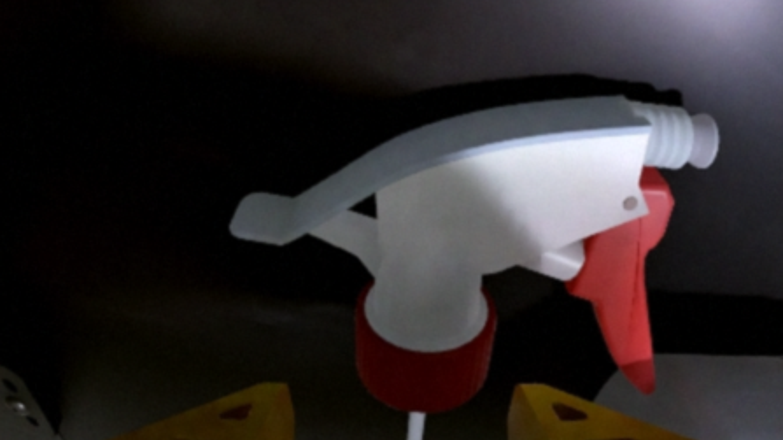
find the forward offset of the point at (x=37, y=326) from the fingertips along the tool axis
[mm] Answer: 44
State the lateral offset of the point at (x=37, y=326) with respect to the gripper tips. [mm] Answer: left by 123
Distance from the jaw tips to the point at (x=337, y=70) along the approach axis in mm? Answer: 27
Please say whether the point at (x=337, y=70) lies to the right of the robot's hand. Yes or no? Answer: no
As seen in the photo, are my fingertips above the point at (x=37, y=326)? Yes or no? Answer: no
